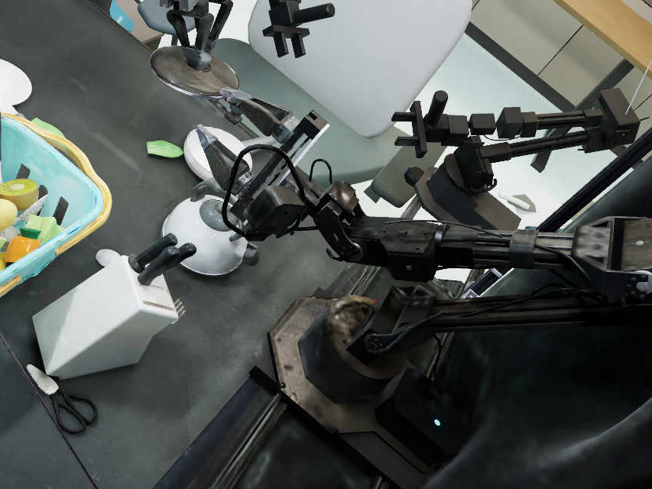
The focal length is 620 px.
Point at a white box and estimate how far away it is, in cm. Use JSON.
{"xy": [93, 322], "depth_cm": 66.8}
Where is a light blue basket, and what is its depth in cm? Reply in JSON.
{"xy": [24, 133], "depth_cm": 72.4}
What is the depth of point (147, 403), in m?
0.734
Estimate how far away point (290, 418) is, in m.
0.816
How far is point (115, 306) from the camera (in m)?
0.662
